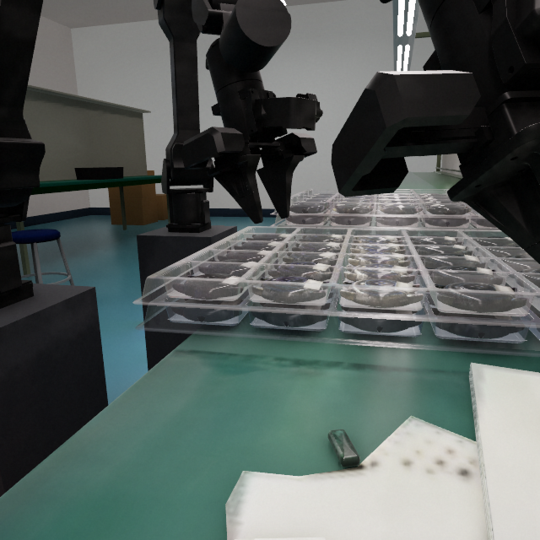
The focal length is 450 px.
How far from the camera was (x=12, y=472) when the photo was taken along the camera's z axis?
360mm

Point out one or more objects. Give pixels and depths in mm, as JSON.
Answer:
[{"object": "small dark block", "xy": [349, 457], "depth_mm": 175}]

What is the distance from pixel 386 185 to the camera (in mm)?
215

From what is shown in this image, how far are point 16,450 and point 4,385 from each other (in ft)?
0.19

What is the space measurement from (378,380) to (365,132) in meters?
0.14

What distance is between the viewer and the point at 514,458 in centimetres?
16.4

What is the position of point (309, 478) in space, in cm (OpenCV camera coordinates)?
(1.5, 7.8, 16.7)

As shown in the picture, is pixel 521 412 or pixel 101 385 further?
pixel 101 385

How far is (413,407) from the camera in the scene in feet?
0.72

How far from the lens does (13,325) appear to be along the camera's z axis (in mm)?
355

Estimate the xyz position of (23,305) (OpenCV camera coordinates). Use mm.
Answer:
(-218, 32, 397)

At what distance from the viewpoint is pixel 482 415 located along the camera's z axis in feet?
0.63

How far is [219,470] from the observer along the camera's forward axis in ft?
0.58

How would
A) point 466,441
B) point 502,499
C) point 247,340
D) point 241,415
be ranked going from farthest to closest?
point 247,340
point 241,415
point 466,441
point 502,499

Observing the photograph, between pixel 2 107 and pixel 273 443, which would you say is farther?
pixel 2 107

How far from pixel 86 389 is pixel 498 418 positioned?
38.5 centimetres

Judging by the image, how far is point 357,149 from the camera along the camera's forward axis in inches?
7.29

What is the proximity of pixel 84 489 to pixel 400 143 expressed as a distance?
0.604 feet
